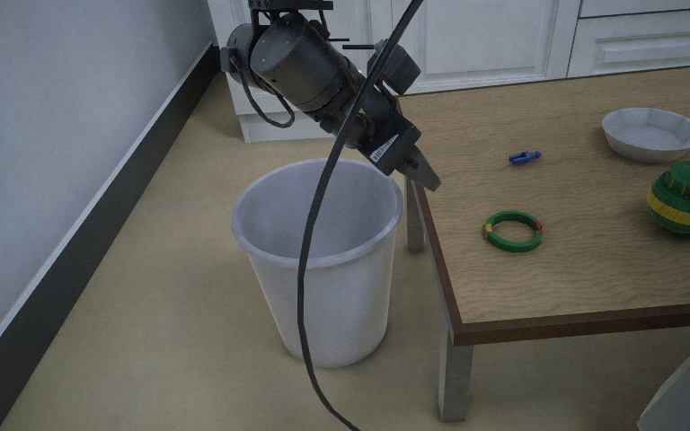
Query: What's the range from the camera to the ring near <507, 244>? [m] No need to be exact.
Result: 0.45 m
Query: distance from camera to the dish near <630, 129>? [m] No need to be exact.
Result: 0.60 m
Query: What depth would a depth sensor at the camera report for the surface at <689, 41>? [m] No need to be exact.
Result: 1.07 m
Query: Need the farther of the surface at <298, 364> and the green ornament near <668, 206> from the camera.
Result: the surface at <298, 364>
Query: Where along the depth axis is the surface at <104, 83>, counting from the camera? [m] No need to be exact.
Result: 1.02 m
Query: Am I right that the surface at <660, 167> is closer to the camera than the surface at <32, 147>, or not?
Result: yep
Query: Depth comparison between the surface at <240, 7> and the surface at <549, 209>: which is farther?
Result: the surface at <240, 7>
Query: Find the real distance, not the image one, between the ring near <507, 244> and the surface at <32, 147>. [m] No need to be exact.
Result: 0.76 m
